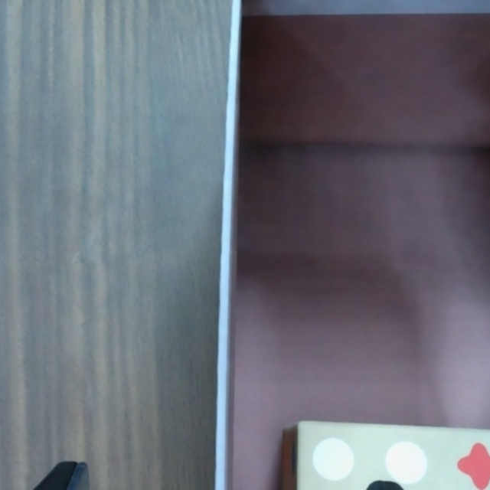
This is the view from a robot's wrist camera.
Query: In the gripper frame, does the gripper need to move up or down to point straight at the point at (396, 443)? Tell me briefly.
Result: Move down.
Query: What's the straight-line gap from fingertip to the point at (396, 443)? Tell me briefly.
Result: 0.082 metres, roughly.
